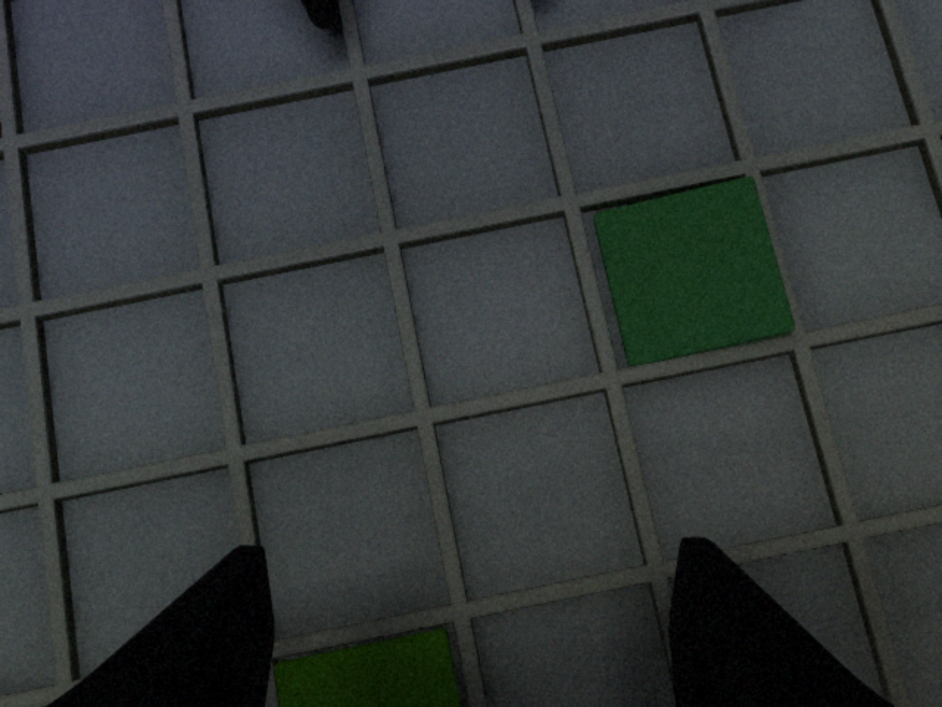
the green square tile at (x=704, y=246) alignment move from the tool axis: Right by 4 centimeters / up by 1 centimeter
gripper tip distance to point (x=558, y=128): 8 centimeters
lateral move to align with point (x=75, y=15): Left by 7 centimeters
